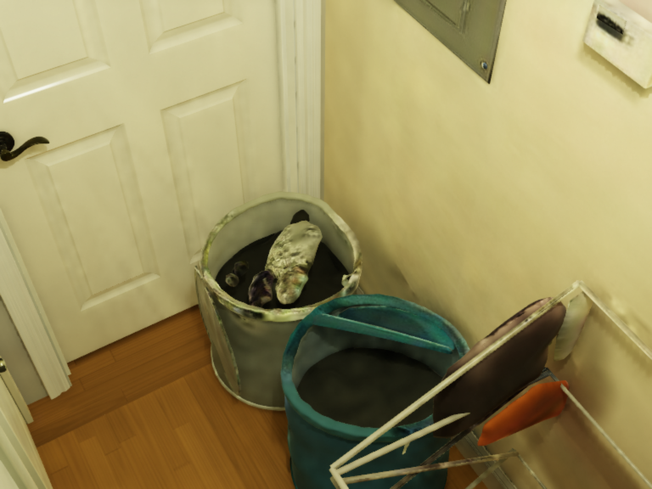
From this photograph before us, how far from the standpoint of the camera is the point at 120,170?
86.62 inches

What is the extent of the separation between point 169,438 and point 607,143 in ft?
5.23

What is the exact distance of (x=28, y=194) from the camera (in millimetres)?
2086

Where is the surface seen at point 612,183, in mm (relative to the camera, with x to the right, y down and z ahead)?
(483, -102, 1415)

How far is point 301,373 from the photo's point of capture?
7.441ft

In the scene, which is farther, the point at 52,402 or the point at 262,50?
the point at 52,402

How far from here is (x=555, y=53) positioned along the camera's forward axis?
1.41m

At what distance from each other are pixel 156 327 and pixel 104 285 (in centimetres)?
30.7

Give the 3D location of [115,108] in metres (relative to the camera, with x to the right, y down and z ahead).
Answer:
(-0.513, -0.332, 2.047)

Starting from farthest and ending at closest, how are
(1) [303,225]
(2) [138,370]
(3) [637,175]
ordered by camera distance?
(2) [138,370] > (1) [303,225] > (3) [637,175]

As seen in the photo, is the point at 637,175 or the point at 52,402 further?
the point at 52,402

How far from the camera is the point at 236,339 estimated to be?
7.646 feet

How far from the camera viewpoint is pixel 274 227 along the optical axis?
2.55 meters

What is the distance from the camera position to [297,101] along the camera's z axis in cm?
225.0

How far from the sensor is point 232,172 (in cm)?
241.9

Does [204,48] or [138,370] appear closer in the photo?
[204,48]

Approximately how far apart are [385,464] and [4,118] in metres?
1.21

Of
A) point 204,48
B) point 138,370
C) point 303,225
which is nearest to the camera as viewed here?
point 204,48

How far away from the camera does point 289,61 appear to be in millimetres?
2177

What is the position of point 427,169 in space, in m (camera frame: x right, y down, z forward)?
(0.237, -0.175, 1.957)

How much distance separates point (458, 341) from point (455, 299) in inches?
4.16

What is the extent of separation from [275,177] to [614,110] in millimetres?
1341

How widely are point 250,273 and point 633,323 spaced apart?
123.1 cm
